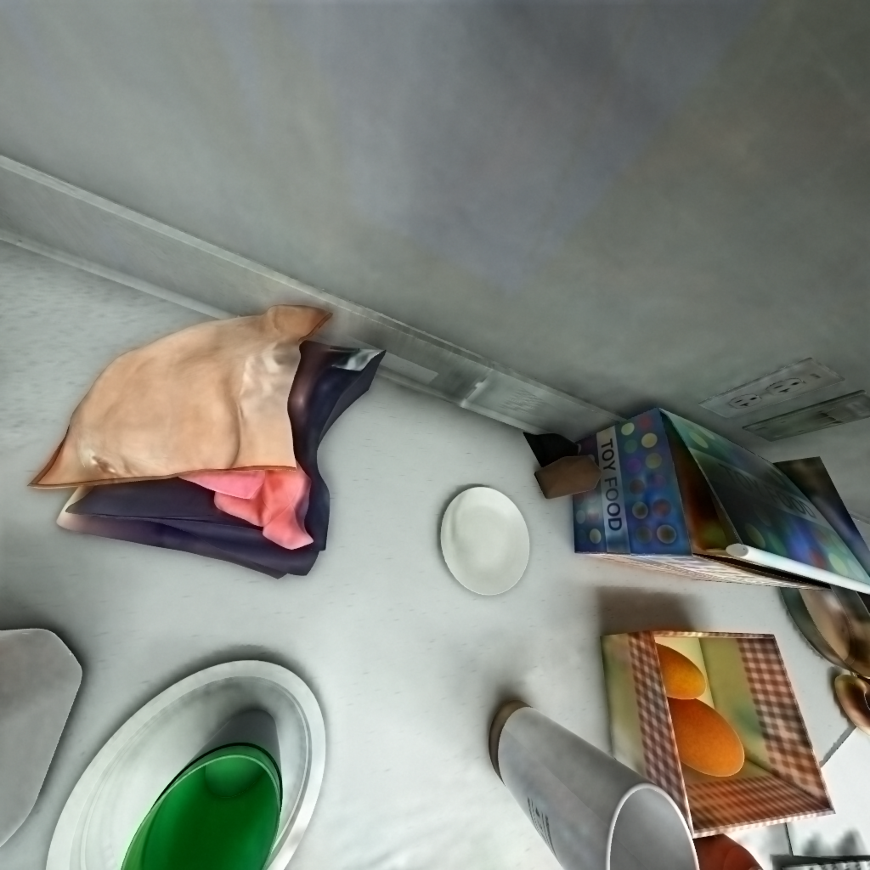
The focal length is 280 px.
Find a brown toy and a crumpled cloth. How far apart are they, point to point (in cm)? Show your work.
Brown toy: pixel (580, 478), depth ~ 41.4 cm
Crumpled cloth: pixel (233, 363), depth ~ 29.6 cm
Gap in the image plane ~ 45.5 cm
Depth gap = 41.4 - 29.6 = 11.8 cm
Distance = sqrt(gap in the image plane**2 + depth gap**2) = sqrt(45.5**2 + 11.8**2) = 47.0 cm
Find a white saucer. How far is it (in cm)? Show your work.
Position in the image: (495, 543)
Edge pixels: (484, 487), (484, 594)
Size in the image = 594 - 487 = 107 px
Real size ~ 14.3 cm
Distance = focal length * real size / size in the image = 280 * 14.3 / 107 = 37.4 cm
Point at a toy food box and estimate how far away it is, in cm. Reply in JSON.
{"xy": [800, 530], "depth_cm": 34.6}
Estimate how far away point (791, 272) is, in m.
0.245
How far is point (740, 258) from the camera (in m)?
0.243
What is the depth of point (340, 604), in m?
0.316
